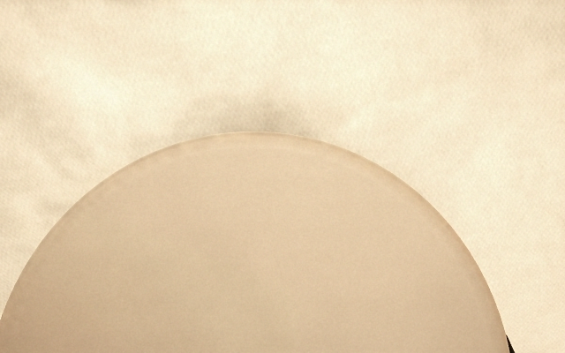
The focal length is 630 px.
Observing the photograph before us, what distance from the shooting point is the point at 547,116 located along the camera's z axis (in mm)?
218

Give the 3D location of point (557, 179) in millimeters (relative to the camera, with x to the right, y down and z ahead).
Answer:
(101, 1, 230)

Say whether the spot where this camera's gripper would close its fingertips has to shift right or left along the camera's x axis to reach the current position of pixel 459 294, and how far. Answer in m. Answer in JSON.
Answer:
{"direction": "right", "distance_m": 0.033}

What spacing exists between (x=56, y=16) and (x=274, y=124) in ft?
0.24

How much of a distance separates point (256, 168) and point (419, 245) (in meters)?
0.03

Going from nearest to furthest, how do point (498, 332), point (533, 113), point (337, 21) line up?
1. point (498, 332)
2. point (337, 21)
3. point (533, 113)

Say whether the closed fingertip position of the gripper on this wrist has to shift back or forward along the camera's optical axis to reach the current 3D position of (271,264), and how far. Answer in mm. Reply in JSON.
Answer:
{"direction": "back", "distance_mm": 36}

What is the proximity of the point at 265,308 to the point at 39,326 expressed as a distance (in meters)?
0.04

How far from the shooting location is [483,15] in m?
0.20

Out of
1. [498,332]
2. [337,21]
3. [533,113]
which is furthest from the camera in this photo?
[533,113]

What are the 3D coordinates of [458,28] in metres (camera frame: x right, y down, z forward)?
(0.056, -0.047, 0.200)

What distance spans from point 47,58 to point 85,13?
2.0cm

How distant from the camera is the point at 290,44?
0.19 m

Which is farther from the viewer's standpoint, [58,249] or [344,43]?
[344,43]

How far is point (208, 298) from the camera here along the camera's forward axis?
0.10 meters

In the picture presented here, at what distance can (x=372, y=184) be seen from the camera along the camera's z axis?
0.339 feet

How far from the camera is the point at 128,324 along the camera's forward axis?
9.7 centimetres

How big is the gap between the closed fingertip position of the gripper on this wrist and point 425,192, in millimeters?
107

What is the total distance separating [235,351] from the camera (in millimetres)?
95

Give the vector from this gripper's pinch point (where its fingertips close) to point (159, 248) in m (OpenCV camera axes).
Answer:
(-0.015, -0.019, -0.035)

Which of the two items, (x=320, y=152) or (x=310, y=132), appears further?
(x=310, y=132)

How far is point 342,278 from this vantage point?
9.9 cm

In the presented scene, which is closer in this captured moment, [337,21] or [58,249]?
[58,249]

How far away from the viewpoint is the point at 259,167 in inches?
4.10

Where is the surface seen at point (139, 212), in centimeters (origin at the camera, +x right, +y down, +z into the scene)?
(-2.3, 0.6, 10.2)

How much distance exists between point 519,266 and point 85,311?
19.3 centimetres
